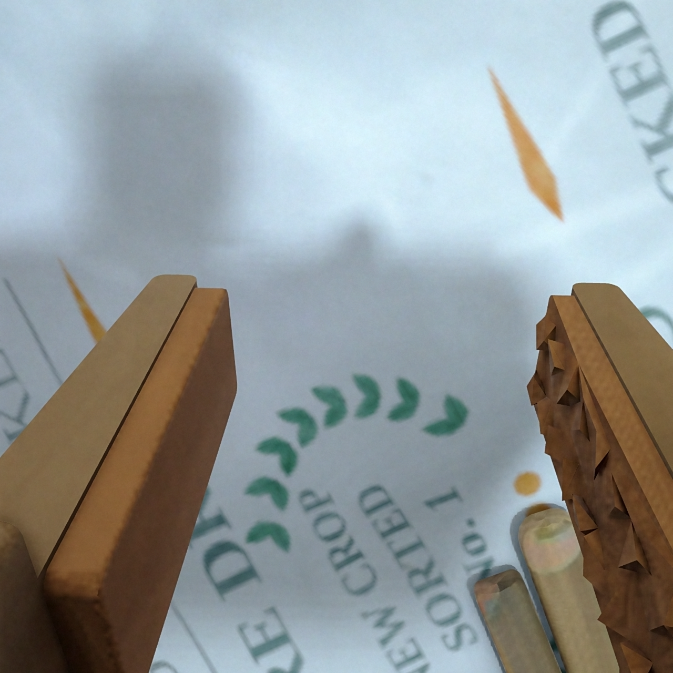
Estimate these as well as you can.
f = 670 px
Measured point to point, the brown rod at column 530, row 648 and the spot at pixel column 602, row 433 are 139 millimeters apart.
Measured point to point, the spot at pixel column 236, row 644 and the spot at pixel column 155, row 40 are 149 millimeters apart.
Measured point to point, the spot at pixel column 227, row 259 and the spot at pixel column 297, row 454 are 50 millimeters apart.
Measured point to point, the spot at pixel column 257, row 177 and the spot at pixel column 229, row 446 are 65 millimeters apart.
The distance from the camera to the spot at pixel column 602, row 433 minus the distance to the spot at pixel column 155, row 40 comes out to -108 millimeters.
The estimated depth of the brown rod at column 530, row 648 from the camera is 165 millimeters.
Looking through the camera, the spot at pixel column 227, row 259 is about 162 millimeters away.
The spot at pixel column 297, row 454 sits 165 millimeters from the camera.
